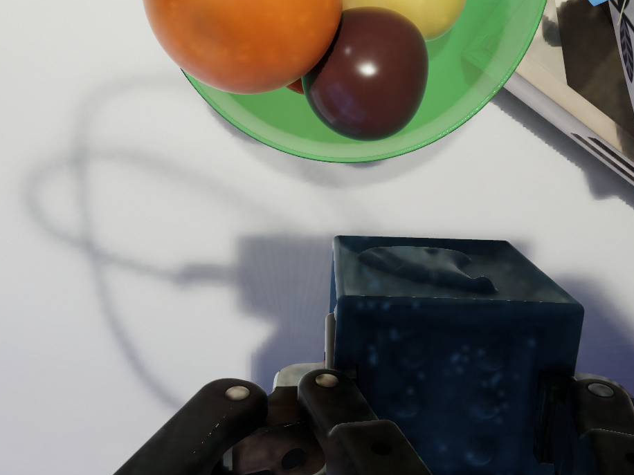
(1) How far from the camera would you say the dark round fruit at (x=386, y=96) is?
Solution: around 223 mm
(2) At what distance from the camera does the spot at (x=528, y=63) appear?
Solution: around 258 mm
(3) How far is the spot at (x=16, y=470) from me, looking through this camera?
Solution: around 375 mm
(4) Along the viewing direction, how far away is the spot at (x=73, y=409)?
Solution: around 364 mm
